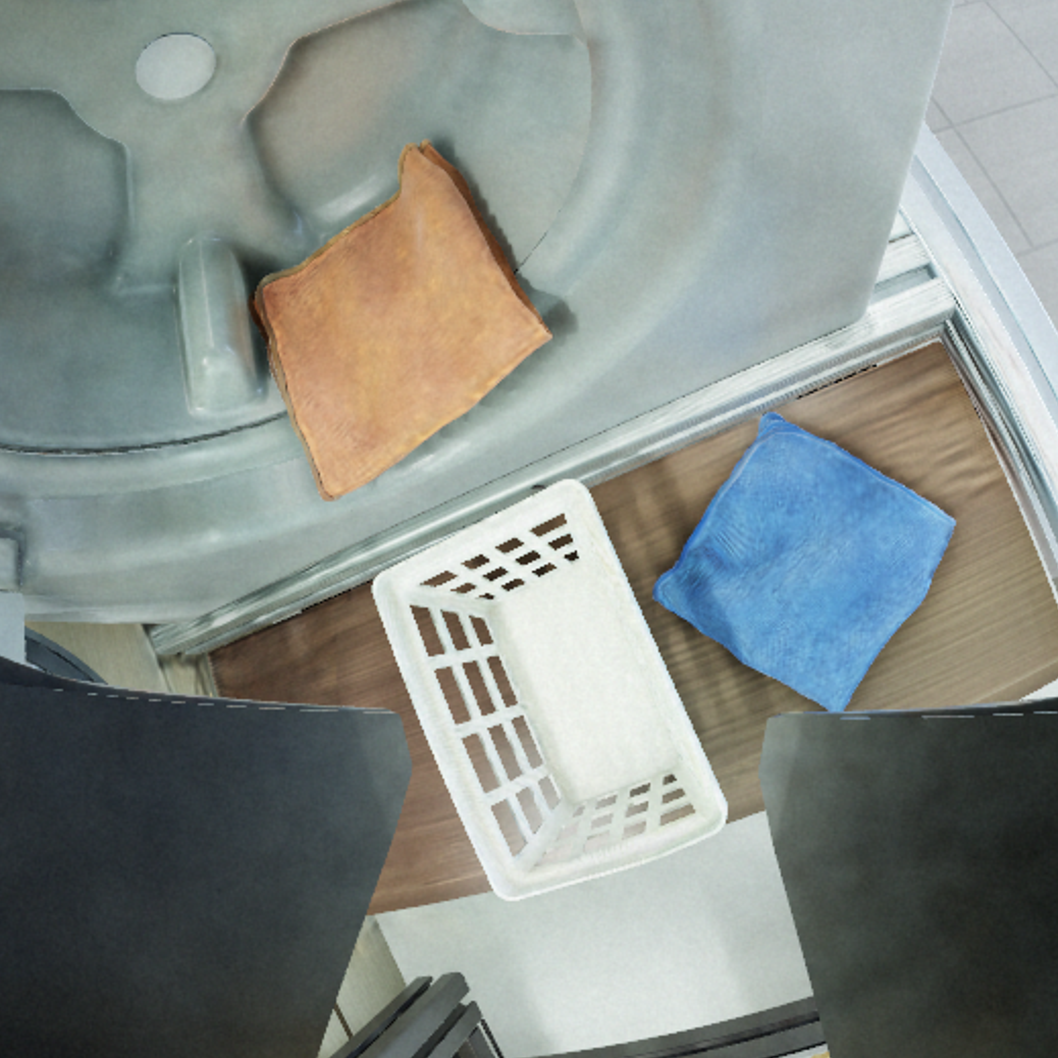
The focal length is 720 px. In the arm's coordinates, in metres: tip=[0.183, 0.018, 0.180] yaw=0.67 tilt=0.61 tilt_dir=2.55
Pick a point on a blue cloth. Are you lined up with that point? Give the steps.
Blue cloth: pixel (806, 559)
Going straight down, the gripper lands at: (709, 644)
Gap right in the image ≈ 0.043 m
Gap up in the image ≈ 0.037 m
Image right, in the arm's axes = (cos(yaw), sin(yaw)) = (cos(0.67), sin(0.67)) = (0.784, 0.621)
Image up, in the arm's axes = (-sin(yaw), cos(yaw)) = (-0.621, 0.784)
Move = gap right · image right + gap up · image up = 0.043 · (0.784, 0.621) + 0.037 · (-0.621, 0.784) = (0.011, 0.056) m
Goal = tip + move = (0.183, 0.018) + (0.011, 0.056) = (0.194, 0.074) m
Length of the move = √(0.011² + 0.056²) = 0.057 m
Lined up (within 0.02 m)? 0.057 ≥ 0.02, so no
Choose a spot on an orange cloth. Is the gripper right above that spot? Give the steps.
Orange cloth: pixel (422, 257)
Going straight down, the gripper lands at: (709, 644)
Gap right in the image ≈ -0.085 m
Gap up in the image ≈ 0.135 m
Image right, in the arm's axes = (cos(yaw), sin(yaw)) = (cos(0.67), sin(0.67)) = (0.784, 0.621)
Image up, in the arm's axes = (-sin(yaw), cos(yaw)) = (-0.621, 0.784)
Move = gap right · image right + gap up · image up = -0.085 · (0.784, 0.621) + 0.135 · (-0.621, 0.784) = (-0.150, 0.053) m
Goal = tip + move = (0.183, 0.018) + (-0.150, 0.053) = (0.033, 0.071) m
Length of the move = √((-0.150)² + 0.053²) = 0.159 m
Lined up (within 0.02 m)? 0.159 ≥ 0.02, so no
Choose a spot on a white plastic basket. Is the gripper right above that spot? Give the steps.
White plastic basket: pixel (586, 647)
Going straight down, the gripper lands at: (709, 644)
Gap right in the image ≈ -0.056 m
Gap up in the image ≈ -0.002 m
Image right, in the arm's axes = (cos(yaw), sin(yaw)) = (cos(0.67), sin(0.67)) = (0.784, 0.621)
Image up, in the arm's axes = (-sin(yaw), cos(yaw)) = (-0.621, 0.784)
Move = gap right · image right + gap up · image up = -0.056 · (0.784, 0.621) + (-0.002) · (-0.621, 0.784) = (-0.043, -0.036) m
Goal = tip + move = (0.183, 0.018) + (-0.043, -0.036) = (0.140, -0.018) m
Length of the move = √((-0.043)² + (-0.036)²) = 0.056 m
Lined up (within 0.02 m)? 0.056 ≥ 0.02, so no
